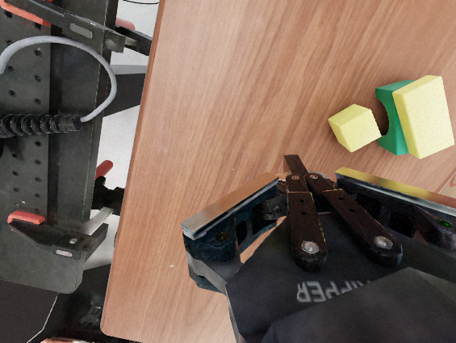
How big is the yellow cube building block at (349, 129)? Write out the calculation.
True span ~ 3.7 cm
Edge pixels: (336, 137), (373, 117)
Apparent span = sqrt((373 - 336)**2 + (137 - 117)**2) = 42 px
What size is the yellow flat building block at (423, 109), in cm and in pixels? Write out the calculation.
True span ~ 6.1 cm
Edge pixels: (415, 81), (435, 152)
Apparent span = sqrt((435 - 415)**2 + (152 - 81)**2) = 74 px
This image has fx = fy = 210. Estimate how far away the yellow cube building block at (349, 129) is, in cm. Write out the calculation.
Distance = focal length * true span / apparent span = 210 * 3.7 / 42 = 18.5 cm
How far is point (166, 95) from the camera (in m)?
0.199
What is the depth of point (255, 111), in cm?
20.5
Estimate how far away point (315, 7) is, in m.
0.174
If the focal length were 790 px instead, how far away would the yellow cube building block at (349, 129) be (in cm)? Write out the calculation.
Distance = focal length * true span / apparent span = 790 * 3.7 / 42 = 69.6 cm
